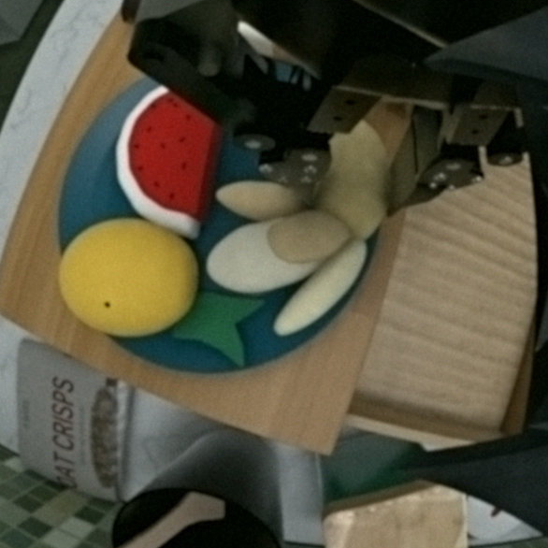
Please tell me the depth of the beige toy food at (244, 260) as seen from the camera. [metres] Roughly 0.184 m
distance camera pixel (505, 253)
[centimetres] Roughly 35.2 cm
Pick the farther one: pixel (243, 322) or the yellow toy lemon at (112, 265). Pixel (243, 322)
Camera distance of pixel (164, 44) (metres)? Roughly 0.063 m
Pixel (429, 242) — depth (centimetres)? Roughly 35.9 cm
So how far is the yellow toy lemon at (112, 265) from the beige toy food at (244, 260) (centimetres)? Roughly 8.2 cm
